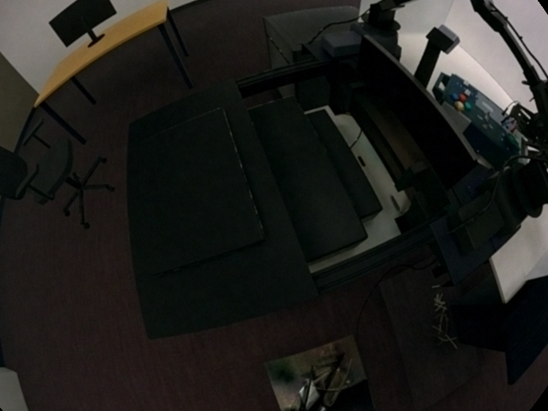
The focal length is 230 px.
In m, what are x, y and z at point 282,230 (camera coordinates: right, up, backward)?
(0.015, -0.041, -0.388)

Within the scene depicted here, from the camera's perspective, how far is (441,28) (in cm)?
24.3

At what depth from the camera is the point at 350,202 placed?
0.462 m

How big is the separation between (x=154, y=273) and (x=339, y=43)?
0.708m

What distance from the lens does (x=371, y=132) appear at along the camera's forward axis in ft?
1.785

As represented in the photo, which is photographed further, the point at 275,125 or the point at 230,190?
the point at 275,125

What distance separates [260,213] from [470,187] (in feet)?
1.472

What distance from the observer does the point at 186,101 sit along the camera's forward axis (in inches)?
20.94

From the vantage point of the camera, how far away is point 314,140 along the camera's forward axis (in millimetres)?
523

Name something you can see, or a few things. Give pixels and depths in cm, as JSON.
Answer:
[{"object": "cart", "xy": [182, 213], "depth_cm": 40.0}]

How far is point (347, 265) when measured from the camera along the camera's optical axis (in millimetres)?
369

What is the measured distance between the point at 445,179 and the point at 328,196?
25.7cm

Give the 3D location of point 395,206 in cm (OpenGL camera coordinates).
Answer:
(32.2, -0.5, -55.8)

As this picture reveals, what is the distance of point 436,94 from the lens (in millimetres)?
525

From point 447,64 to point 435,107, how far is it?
700 mm

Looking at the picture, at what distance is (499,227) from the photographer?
0.302 m

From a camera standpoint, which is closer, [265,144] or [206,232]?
[206,232]

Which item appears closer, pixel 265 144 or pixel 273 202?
pixel 273 202
